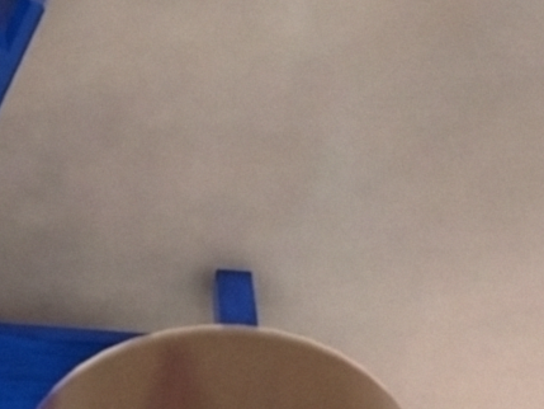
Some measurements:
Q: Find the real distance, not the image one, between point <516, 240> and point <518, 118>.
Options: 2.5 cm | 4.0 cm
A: 2.5 cm
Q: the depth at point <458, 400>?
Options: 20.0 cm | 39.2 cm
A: 20.0 cm
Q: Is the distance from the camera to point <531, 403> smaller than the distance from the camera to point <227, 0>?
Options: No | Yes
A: No
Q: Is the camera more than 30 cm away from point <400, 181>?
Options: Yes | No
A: No
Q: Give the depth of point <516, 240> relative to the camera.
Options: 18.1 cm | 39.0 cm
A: 18.1 cm
